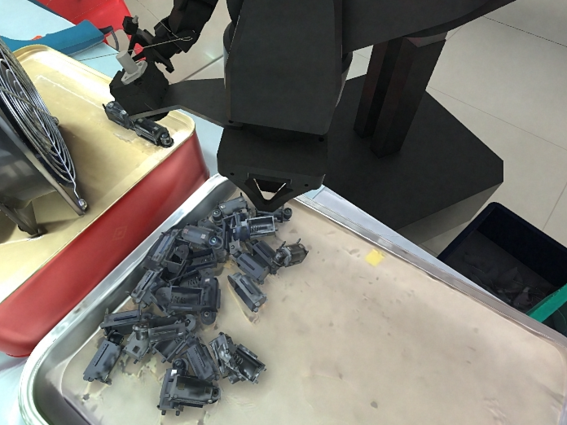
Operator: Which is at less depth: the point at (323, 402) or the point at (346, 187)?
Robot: the point at (323, 402)
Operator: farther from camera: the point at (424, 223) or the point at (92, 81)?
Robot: the point at (424, 223)
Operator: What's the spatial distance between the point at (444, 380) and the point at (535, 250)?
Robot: 86.5 centimeters
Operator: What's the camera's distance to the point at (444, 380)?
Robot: 25.5 centimeters
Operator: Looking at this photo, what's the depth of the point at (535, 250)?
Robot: 92.1 centimeters
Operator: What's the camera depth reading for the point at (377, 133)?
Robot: 101.8 centimeters
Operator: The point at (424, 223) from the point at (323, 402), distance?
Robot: 83.6 centimeters
